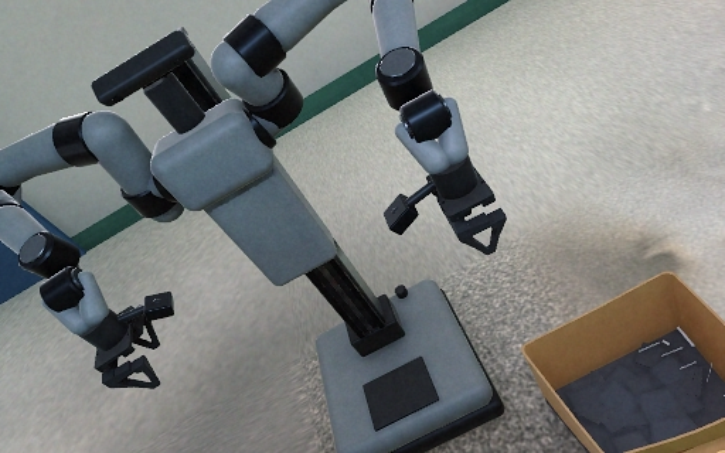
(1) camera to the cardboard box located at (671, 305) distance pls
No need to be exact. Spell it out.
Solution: Four feet.
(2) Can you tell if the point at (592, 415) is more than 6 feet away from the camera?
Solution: No.
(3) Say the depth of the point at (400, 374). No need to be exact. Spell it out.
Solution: Five feet.
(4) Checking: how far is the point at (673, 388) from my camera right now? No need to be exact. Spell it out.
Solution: Four feet.
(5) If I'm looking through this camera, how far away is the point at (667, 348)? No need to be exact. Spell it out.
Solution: Four feet.
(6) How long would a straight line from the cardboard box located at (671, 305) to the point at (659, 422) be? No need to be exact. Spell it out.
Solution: One foot.
